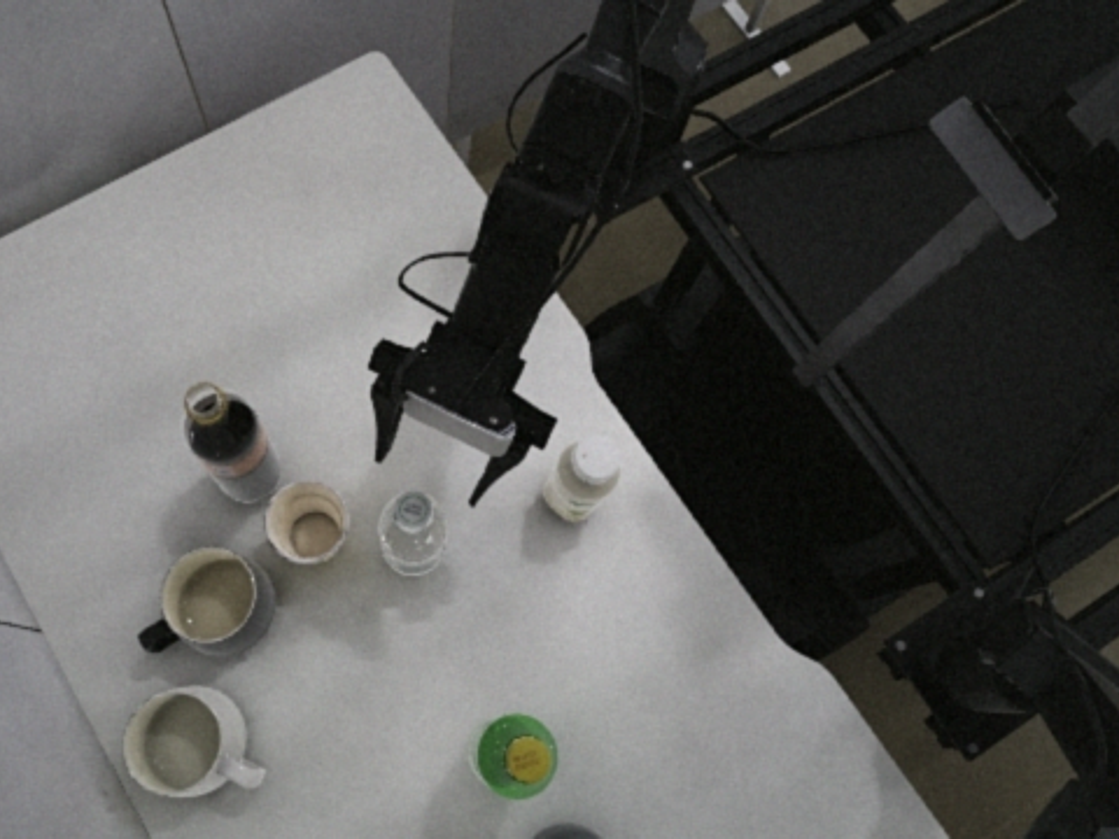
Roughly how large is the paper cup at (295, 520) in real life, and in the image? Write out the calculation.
Physical size ≈ 7.5 cm
Edges: (264, 520), (349, 520)
Size in pixels = 349 - 264 = 85 px
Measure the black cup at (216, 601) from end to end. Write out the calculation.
Physical size ≈ 9.9 cm
Edges: (160, 600), (274, 604)
Size in pixels = sqrt((274 - 160)^2 + (604 - 600)^2) = 114 px
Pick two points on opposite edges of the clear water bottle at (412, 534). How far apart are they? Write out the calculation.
Physical size ≈ 5.6 cm
Edges: (380, 534), (447, 534)
Size in pixels = 447 - 380 = 67 px
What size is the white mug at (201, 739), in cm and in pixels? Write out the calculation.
Physical size ≈ 11.2 cm
Edges: (121, 752), (247, 732)
Size in pixels = sqrt((247 - 121)^2 + (752 - 732)^2) = 128 px
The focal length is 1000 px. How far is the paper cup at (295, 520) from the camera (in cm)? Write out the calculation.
Depth = focal length * physical size / size in pixels = 1000 * 7.5 / 85 = 88.2 cm
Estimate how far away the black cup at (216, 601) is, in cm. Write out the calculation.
Depth = focal length * physical size / size in pixels = 1000 * 9.9 / 114 = 86.8 cm
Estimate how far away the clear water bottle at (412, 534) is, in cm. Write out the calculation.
Depth = focal length * physical size / size in pixels = 1000 * 5.6 / 67 = 83.6 cm
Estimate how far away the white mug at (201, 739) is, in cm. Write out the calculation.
Depth = focal length * physical size / size in pixels = 1000 * 11.2 / 128 = 87.5 cm
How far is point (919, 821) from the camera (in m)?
0.905
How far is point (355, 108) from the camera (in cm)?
109.9
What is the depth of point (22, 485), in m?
0.963
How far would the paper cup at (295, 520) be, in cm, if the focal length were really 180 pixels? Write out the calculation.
Depth = focal length * physical size / size in pixels = 180 * 7.5 / 85 = 15.9 cm
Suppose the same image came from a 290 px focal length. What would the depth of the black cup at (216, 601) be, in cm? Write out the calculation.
Depth = focal length * physical size / size in pixels = 290 * 9.9 / 114 = 25.2 cm
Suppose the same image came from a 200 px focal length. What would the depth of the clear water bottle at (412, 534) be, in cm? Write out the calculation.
Depth = focal length * physical size / size in pixels = 200 * 5.6 / 67 = 16.7 cm
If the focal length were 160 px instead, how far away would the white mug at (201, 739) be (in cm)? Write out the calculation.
Depth = focal length * physical size / size in pixels = 160 * 11.2 / 128 = 14.0 cm
